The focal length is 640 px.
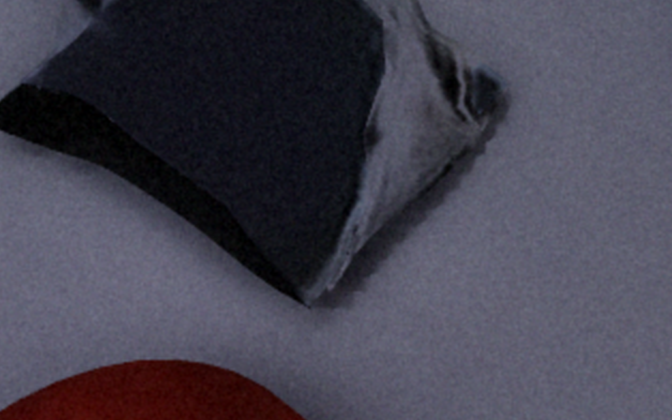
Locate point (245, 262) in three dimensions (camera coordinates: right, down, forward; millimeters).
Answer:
(-13, 8, 100)

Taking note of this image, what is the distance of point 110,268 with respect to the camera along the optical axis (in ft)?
0.350

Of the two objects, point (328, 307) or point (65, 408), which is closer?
point (65, 408)

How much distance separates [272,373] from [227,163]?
0.032 meters

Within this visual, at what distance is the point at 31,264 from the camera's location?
0.108 metres

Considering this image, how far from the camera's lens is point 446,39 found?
4.48 inches

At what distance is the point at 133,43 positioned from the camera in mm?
109

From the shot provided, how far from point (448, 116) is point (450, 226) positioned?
0.018 metres

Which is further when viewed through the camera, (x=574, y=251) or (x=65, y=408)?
(x=574, y=251)

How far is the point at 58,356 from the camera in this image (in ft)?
0.336

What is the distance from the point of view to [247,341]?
0.101 metres

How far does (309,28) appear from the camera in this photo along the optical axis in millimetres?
110

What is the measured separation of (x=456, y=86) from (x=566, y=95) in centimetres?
2.2

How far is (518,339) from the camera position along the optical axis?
0.323 ft

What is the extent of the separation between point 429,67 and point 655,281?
5.2 cm

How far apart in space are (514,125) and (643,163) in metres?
0.024

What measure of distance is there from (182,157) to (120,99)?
14 millimetres

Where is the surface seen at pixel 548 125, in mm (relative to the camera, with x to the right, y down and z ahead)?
(38, -15, 111)

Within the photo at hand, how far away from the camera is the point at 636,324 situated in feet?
0.322

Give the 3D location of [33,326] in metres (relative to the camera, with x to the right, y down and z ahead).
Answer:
(-0.045, 0.017, 0.104)
